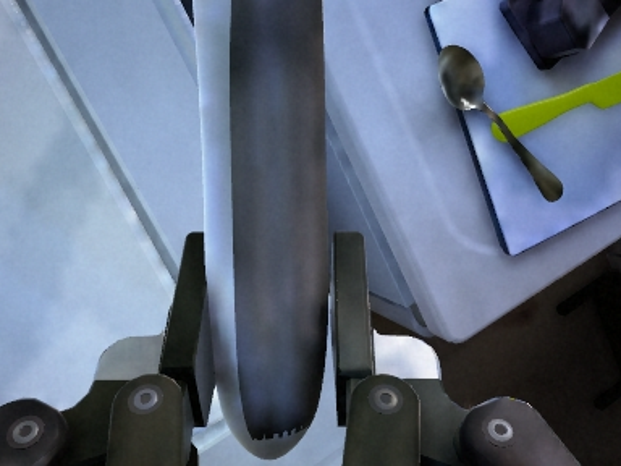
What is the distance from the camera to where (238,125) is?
4.43 inches

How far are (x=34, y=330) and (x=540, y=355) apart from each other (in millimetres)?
1491

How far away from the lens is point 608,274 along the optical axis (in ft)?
5.457

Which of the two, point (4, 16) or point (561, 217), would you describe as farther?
point (561, 217)

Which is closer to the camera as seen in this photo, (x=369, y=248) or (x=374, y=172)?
(x=374, y=172)

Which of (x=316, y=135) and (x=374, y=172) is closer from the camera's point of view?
(x=316, y=135)

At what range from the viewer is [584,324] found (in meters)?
1.682

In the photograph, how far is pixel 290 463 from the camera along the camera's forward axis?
1.477ft

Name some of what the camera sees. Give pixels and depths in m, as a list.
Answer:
- metal spoon (468,83): 0.458 m
- yellow green utensil (615,94): 0.500 m

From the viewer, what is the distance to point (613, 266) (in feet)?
5.515

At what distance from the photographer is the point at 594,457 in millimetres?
1736

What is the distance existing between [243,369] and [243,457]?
0.335 meters

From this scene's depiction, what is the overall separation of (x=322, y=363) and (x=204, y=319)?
28mm

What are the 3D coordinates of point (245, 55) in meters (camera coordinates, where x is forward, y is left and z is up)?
(0.109, 0.011, 0.030)

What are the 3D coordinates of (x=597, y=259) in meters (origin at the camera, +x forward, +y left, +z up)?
(1.676, -0.748, -0.069)

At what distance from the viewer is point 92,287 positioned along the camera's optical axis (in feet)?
1.295

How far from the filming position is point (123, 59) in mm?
390

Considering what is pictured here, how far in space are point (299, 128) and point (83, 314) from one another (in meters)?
0.319
